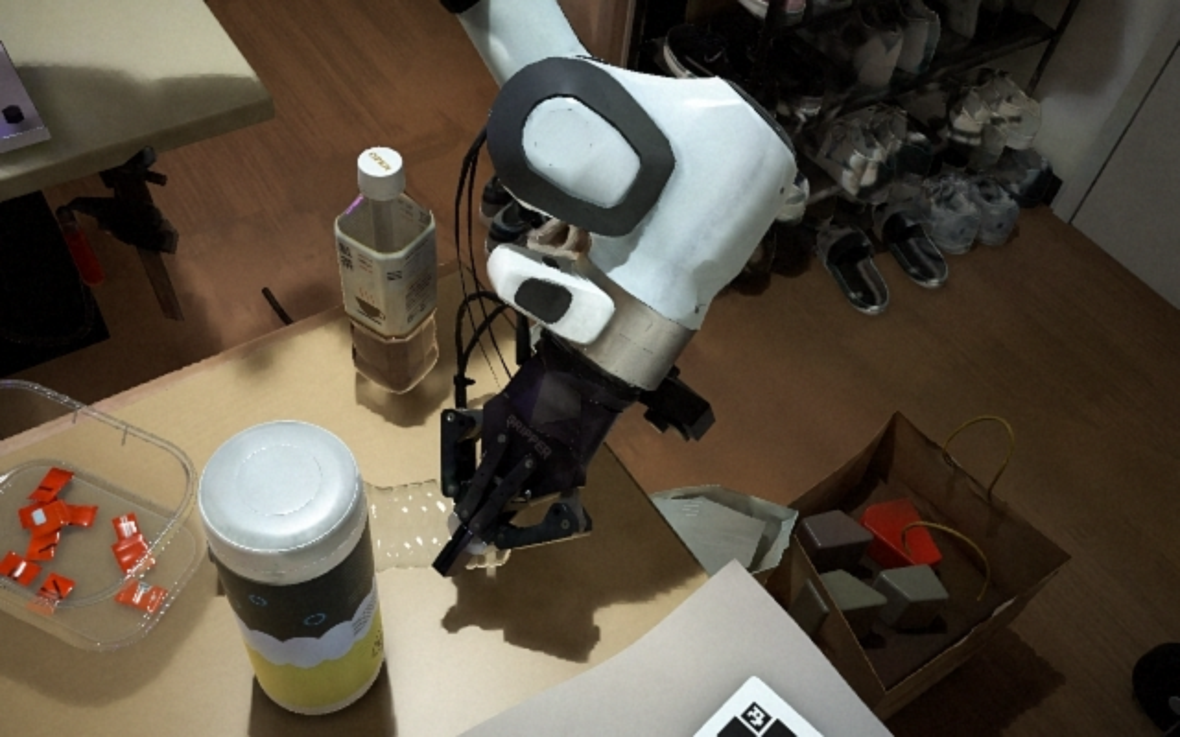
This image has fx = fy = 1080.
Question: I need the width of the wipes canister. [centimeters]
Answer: 8.0

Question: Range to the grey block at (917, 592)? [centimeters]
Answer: 133.4

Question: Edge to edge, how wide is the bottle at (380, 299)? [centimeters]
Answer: 6.8

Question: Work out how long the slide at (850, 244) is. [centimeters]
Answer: 20.0

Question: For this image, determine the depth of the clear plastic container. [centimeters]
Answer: 78.2

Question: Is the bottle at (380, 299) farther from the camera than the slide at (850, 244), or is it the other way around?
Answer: slide

